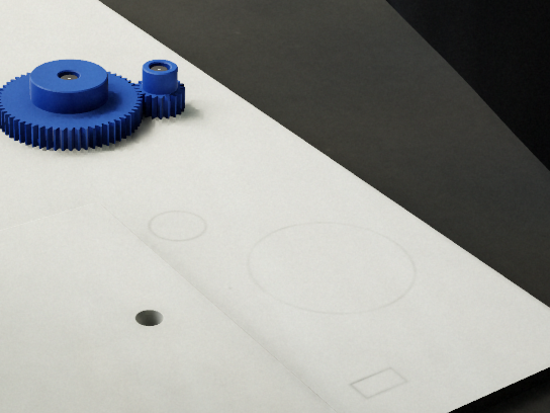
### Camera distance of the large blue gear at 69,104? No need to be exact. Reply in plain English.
59 centimetres.

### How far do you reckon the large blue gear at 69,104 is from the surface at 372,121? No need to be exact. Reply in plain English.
I'd say 14 centimetres.

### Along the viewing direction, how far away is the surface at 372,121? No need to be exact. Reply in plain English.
About 64 centimetres.

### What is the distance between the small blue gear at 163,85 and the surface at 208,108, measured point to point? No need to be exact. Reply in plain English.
I'd say 3 centimetres.

